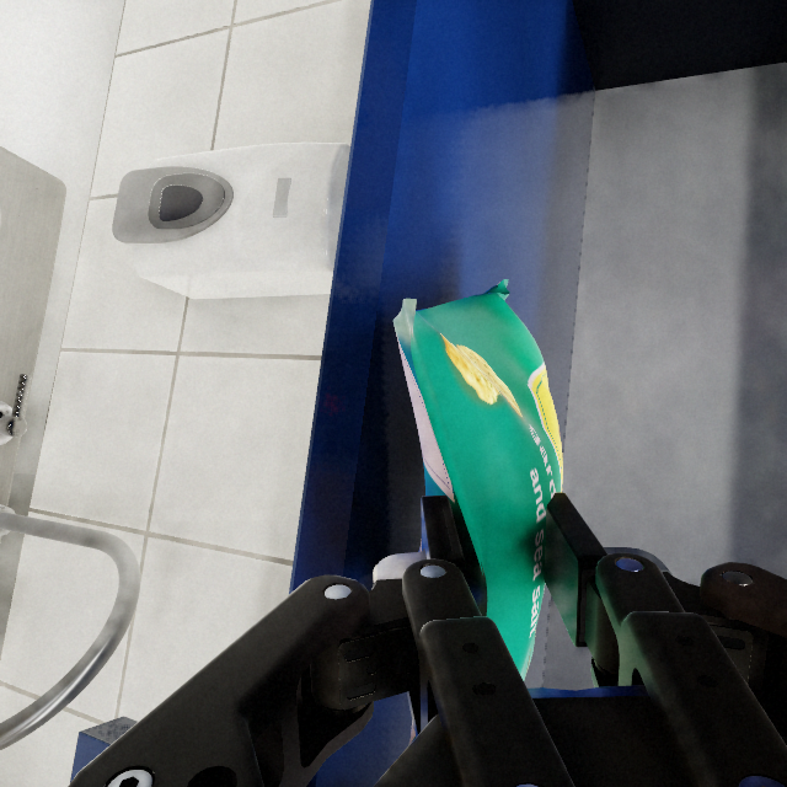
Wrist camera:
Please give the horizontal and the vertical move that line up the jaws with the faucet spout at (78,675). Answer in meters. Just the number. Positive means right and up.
[-0.259, -0.246]
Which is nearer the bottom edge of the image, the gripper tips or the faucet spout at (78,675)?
the faucet spout at (78,675)
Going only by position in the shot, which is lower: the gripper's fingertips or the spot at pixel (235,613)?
the spot at pixel (235,613)
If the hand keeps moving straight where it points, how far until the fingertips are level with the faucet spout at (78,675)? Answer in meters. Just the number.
0.268
